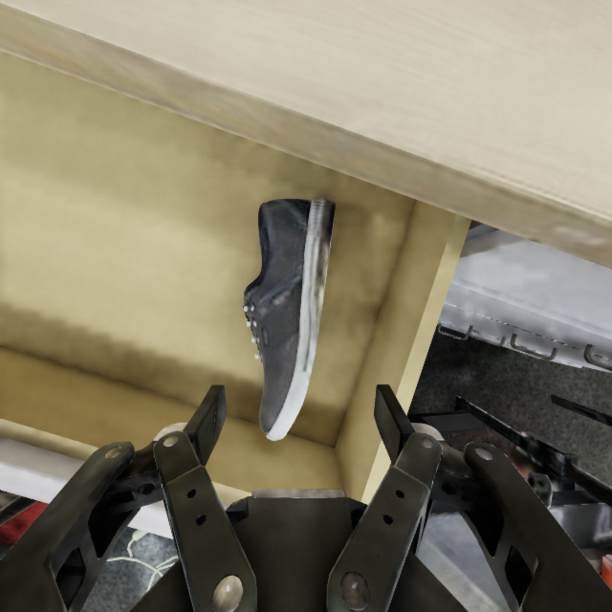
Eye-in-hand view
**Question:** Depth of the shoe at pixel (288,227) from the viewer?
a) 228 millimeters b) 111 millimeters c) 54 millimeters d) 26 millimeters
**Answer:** a) 228 millimeters

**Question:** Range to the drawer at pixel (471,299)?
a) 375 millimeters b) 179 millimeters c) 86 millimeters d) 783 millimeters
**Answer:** a) 375 millimeters

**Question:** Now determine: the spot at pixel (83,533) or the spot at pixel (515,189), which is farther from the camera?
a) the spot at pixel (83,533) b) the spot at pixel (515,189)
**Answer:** b) the spot at pixel (515,189)

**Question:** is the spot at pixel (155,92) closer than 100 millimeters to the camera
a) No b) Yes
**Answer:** a) No

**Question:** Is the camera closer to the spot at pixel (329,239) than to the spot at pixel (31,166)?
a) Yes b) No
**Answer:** a) Yes

